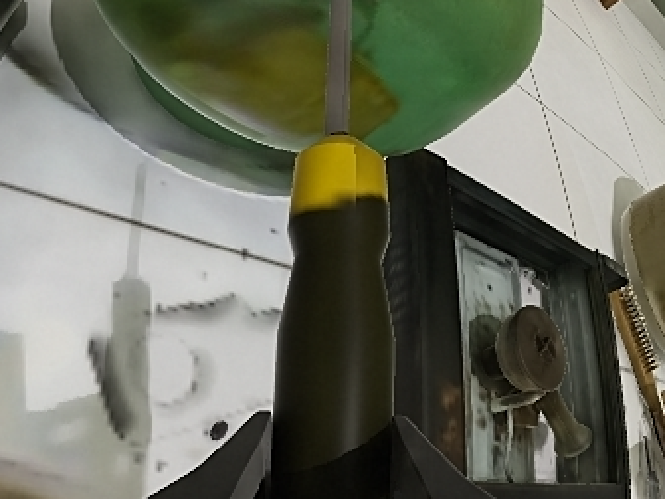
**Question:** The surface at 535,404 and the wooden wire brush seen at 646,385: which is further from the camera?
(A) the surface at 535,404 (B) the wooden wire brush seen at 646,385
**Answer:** B

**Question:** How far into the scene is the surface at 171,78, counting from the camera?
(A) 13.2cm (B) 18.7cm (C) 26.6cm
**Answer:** C

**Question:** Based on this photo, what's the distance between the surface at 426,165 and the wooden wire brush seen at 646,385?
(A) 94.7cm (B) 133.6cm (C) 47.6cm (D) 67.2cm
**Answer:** C

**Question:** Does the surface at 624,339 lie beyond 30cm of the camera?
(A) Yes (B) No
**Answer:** A

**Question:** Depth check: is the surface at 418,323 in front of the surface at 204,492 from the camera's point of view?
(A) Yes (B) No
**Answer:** B

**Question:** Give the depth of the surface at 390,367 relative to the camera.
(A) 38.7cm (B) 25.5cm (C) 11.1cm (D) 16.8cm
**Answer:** C

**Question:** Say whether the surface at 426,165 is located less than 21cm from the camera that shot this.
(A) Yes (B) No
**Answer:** B

